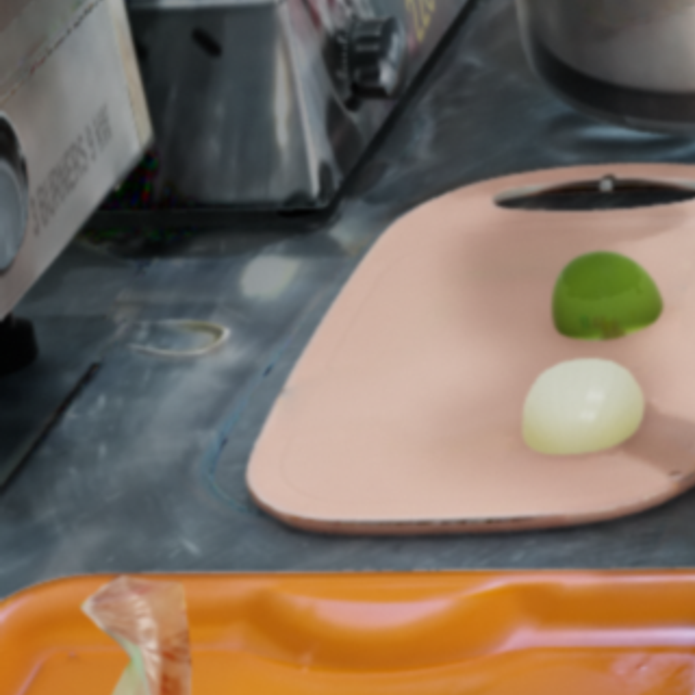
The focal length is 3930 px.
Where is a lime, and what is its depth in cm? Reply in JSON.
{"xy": [615, 292], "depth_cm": 178.6}
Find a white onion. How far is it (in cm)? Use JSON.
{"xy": [596, 411], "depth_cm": 169.4}
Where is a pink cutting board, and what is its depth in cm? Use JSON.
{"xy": [363, 426], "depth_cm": 174.0}
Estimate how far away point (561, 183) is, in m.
1.948
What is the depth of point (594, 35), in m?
1.964
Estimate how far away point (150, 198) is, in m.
1.964
